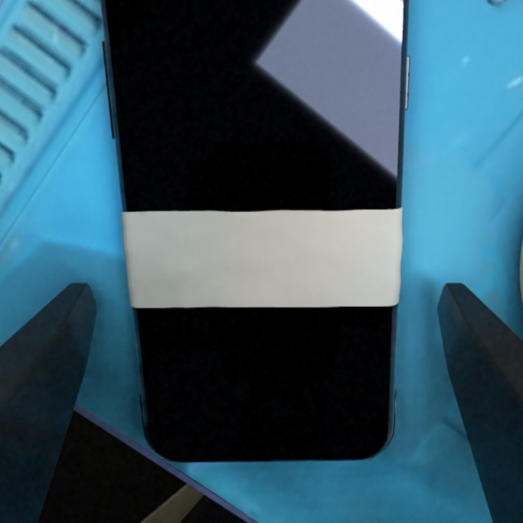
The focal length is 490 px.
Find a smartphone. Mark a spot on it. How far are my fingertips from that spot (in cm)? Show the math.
Where the fingertips would meet: pixel (267, 296), depth: about 12.2 cm
Smartphone: pixel (290, 318), depth: about 12.4 cm
Forward = object depth - fingertip depth = 12.4 - 12.2 = 0.2 cm
Right of the fingertips: about 0.6 cm
Down from the fingertips: about 0.6 cm
Distance = sqrt(forward^2 + right^2 + down^2) = sqrt(0.2^2 + 0.6^2 + 0.6^2) = 0.9 cm
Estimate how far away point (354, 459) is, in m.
0.133
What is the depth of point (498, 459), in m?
0.096
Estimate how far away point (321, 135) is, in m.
0.113
